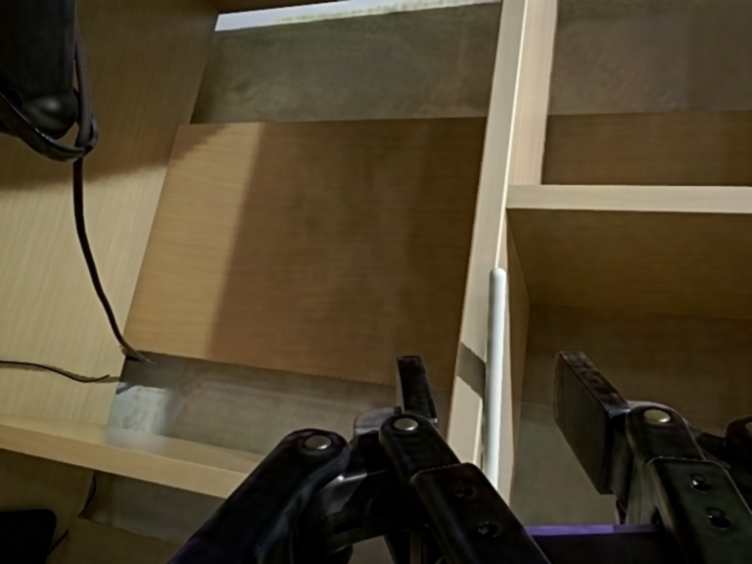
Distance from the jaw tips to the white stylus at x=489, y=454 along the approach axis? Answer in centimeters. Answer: 13.3 centimeters
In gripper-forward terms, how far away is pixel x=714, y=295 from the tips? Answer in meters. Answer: 0.275 meters
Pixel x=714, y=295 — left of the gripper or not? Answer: No
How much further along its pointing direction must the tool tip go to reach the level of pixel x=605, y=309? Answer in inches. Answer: 14.0 inches
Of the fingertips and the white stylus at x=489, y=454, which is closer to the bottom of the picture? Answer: The white stylus at x=489, y=454
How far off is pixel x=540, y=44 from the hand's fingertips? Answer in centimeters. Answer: 40.7 centimeters
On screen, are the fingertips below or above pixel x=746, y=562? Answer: Above
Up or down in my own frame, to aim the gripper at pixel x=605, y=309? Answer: Down
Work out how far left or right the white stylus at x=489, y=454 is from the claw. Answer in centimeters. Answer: 3.3 centimeters right
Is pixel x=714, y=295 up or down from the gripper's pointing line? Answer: Down
